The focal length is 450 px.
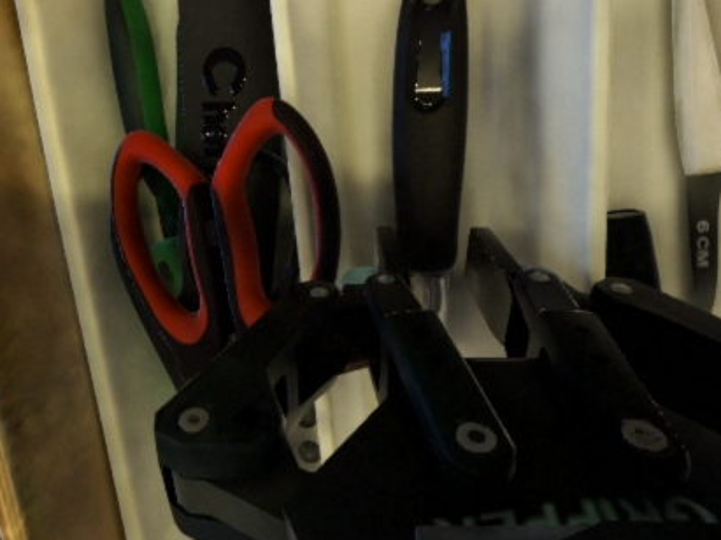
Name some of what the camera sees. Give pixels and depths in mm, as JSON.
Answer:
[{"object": "black handled utensil", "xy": [420, 167], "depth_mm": 168}, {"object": "white handled small knife", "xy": [699, 137], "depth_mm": 162}]

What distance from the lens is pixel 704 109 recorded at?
160mm

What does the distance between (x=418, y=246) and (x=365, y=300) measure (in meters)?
0.06

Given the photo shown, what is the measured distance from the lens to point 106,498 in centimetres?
19.3

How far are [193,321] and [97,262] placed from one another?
0.05 meters

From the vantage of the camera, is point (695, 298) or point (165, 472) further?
point (695, 298)

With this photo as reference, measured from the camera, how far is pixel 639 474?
2.77 inches

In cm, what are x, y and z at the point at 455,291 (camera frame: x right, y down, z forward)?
(3.9, 0.9, 19.7)

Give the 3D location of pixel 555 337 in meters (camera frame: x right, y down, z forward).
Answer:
(0.040, 0.014, 0.097)

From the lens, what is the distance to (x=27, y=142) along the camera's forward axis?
157mm

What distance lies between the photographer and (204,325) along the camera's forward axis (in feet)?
0.53

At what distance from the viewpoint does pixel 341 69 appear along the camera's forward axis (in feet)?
0.59

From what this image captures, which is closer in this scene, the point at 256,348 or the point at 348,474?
the point at 348,474

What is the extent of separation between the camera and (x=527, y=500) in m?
0.07

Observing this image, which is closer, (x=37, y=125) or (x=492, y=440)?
(x=492, y=440)

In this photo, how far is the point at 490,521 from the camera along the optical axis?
6.8cm

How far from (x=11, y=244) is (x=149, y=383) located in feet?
0.29

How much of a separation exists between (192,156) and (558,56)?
142mm
